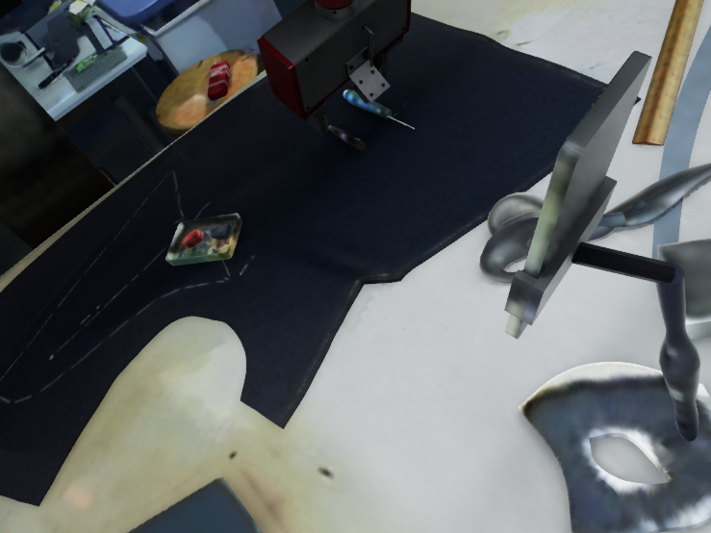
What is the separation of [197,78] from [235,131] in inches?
31.06

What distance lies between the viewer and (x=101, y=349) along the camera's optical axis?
2.436 feet

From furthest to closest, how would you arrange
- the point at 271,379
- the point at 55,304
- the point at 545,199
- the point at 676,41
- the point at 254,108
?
1. the point at 254,108
2. the point at 55,304
3. the point at 676,41
4. the point at 271,379
5. the point at 545,199

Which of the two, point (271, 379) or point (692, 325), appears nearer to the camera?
point (692, 325)

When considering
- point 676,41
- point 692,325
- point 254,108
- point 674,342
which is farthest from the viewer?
point 254,108

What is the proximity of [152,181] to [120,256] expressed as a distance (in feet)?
0.43

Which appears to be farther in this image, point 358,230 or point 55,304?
point 55,304

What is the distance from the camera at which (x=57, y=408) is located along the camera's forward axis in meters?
0.71

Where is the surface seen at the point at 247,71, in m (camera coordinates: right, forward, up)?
(-0.256, 1.552, 0.464)

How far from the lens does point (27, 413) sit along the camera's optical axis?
2.375 ft

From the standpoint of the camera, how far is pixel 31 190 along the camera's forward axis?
0.92m

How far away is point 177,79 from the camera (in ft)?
5.41

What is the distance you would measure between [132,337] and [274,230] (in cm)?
19.6

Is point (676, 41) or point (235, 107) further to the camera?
point (235, 107)

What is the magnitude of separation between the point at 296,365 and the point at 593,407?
0.898 feet

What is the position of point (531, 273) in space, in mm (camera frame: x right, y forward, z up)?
(84, 311, -3)

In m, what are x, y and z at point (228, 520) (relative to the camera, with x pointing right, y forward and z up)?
(-0.107, 0.564, -0.213)

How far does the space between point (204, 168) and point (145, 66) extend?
1110mm

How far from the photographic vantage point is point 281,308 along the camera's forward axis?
684mm

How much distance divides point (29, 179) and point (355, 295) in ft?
1.76

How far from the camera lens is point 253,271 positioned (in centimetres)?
73.1

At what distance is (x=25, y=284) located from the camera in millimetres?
866

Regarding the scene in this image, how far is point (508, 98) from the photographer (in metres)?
0.75
